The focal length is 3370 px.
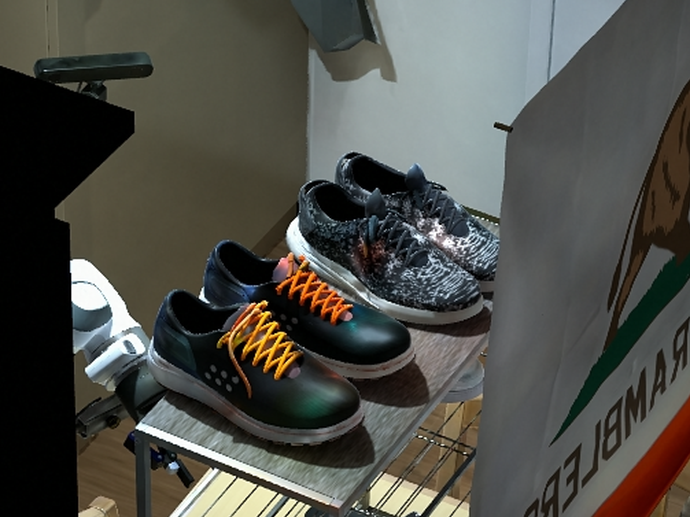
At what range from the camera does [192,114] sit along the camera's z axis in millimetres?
6259

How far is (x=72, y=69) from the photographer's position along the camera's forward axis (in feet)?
16.48

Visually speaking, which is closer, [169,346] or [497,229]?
[169,346]

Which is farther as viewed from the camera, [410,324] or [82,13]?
[82,13]

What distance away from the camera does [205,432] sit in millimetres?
4262

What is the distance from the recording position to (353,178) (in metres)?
4.54

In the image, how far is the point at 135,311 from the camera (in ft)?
20.69

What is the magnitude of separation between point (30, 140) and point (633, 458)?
1.50m

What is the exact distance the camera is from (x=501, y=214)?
10.698 ft

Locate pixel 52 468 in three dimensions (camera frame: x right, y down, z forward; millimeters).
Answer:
(-234, 168, 2705)

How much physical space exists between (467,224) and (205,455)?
53.4cm

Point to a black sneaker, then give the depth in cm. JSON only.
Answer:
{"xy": [366, 248], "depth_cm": 443.9}

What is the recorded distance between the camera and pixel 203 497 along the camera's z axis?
5.11m

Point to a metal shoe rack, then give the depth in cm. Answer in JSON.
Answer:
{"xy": [451, 347], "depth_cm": 440.5}

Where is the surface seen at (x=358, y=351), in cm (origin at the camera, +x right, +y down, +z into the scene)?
(1.8, 11.9, 430.5)

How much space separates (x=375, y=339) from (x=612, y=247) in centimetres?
73.9

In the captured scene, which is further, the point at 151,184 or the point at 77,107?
the point at 151,184

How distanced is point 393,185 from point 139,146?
156.6 cm

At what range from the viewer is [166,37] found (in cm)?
605.8
